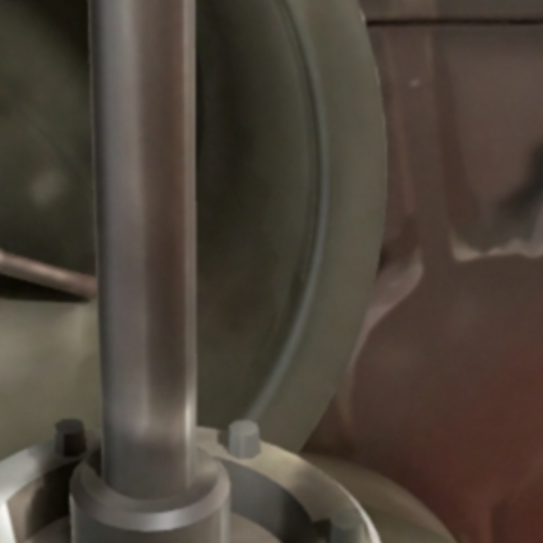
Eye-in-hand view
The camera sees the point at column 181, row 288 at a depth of 109 millimeters.
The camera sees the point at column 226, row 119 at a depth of 297 millimeters.
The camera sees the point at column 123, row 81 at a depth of 101 millimeters.
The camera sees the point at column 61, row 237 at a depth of 314 millimeters.
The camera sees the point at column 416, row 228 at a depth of 310 millimeters.
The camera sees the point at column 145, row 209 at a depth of 105 millimeters.
